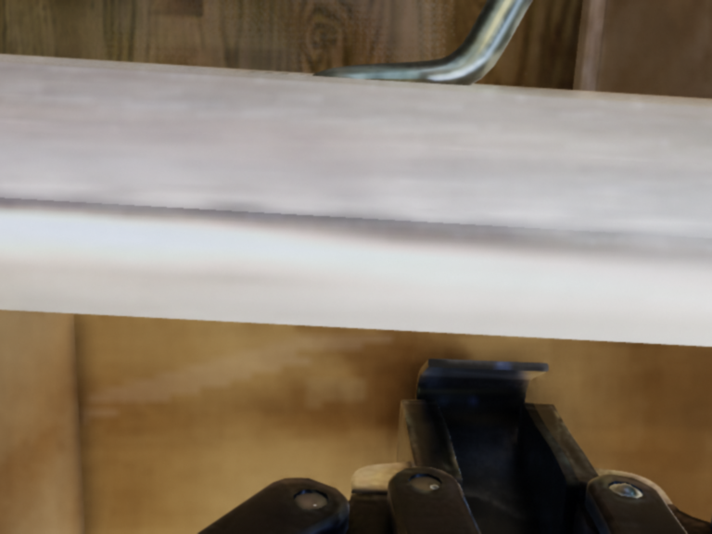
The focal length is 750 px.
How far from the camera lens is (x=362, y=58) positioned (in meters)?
0.89

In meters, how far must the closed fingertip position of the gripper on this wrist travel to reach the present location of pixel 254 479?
0.06

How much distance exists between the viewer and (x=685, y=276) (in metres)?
0.06

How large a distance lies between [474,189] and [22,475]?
0.430 ft

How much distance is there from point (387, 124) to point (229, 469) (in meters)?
0.15

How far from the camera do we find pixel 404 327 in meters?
0.06

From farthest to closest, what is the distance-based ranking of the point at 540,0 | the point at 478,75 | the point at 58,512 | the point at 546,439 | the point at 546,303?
the point at 540,0 > the point at 58,512 > the point at 546,439 > the point at 478,75 > the point at 546,303

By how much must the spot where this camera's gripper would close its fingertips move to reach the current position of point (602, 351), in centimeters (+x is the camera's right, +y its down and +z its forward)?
(3.3, -2.0, 1.4)

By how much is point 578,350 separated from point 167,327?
0.10 metres

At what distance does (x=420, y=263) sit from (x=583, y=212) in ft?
0.04

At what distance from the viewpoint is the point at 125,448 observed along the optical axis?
0.616 feet

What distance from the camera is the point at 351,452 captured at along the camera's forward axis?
188mm

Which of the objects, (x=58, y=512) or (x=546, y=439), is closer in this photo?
(x=546, y=439)

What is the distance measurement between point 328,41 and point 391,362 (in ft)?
2.50

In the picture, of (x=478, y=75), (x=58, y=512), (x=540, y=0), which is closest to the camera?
(x=478, y=75)

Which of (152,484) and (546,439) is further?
(152,484)

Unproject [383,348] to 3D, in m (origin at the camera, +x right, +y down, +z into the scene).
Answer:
(0.007, 0.019, 0.181)

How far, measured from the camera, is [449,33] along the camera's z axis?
88.5 cm

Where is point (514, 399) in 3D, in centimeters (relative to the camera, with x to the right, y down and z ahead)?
(3.6, 3.0, 17.1)

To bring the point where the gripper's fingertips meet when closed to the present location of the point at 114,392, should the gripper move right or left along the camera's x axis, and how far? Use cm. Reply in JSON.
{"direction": "left", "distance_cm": 8.5}

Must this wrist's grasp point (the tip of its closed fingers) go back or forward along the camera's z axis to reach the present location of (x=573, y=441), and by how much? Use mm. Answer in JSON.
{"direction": "back", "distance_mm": 22}

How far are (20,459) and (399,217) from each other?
125mm

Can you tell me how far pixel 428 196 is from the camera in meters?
0.06

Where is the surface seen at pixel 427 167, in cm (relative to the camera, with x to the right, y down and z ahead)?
(0.6, -0.8, 6.0)

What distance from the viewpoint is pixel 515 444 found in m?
0.17

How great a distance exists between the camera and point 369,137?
6.1 centimetres
